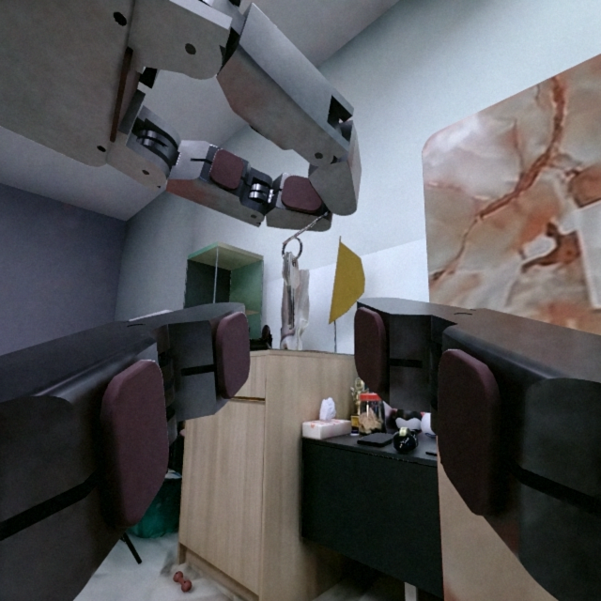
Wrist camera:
### From where the camera sits, does the keys seen at (289, 260) lie nearer than the yellow angular panel seen at (348, 266)?
Options: No | Yes
Yes

### Depth reading at the wooden cabinet door seen at (223, 492)?
Options: 1357 mm | 225 mm | 410 mm | 746 mm
1357 mm

### Depth-wise, how much farther is the point at (269, 363) than the point at (470, 132)?
Options: 864 mm | 1891 mm
864 mm

### Can you measure the yellow angular panel seen at (348, 266) to the keys seen at (289, 260)?
Options: 2644 mm | 1539 mm
1539 mm

### Check whether the distance from the camera to the point at (24, 24) exceeds 100 mm.
Options: Yes | No
Yes

### Camera-to-point at (44, 77) range?
Options: 105 mm | 177 mm | 63 mm
177 mm

### camera-to-point at (236, 432) minus camera-to-point at (103, 125)?
Options: 4359 mm | 2812 mm | 1170 mm | 1814 mm
1170 mm

